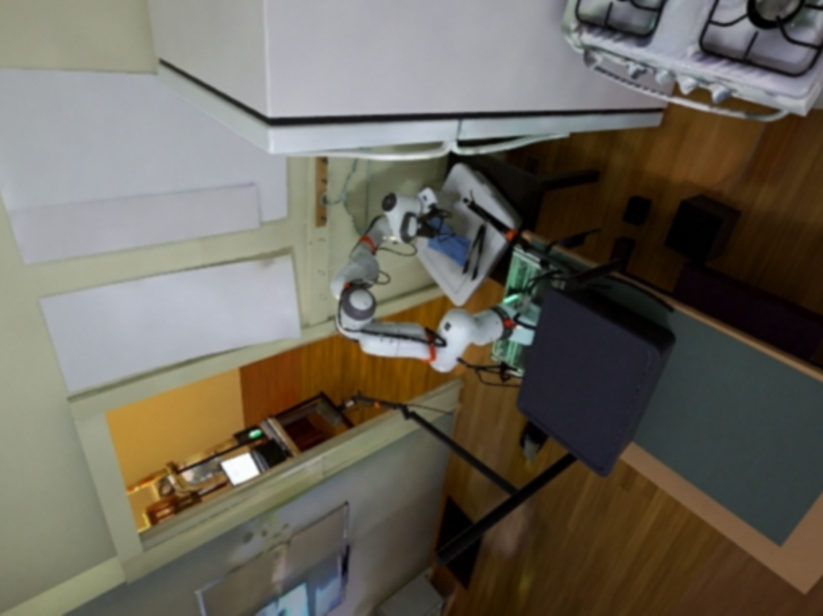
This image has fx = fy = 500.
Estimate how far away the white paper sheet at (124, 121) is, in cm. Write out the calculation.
Physical size: about 37.2 cm
Opposite edges: (122, 199), (126, 73)
Apparent size = sqrt((126 - 122)^2 + (199 - 73)^2) = 126 px
Depth = focal length * physical size / apparent size = 500 * 37.2 / 126 = 147.6 cm
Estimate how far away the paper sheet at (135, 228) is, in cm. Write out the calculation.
Physical size: about 16.2 cm
Opposite edges: (132, 198), (137, 246)
Apparent size = sqrt((137 - 132)^2 + (246 - 198)^2) = 48 px
Depth = focal length * physical size / apparent size = 500 * 16.2 / 48 = 168.8 cm
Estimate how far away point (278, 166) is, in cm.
182.6
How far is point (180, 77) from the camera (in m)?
1.275
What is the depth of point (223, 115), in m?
1.121
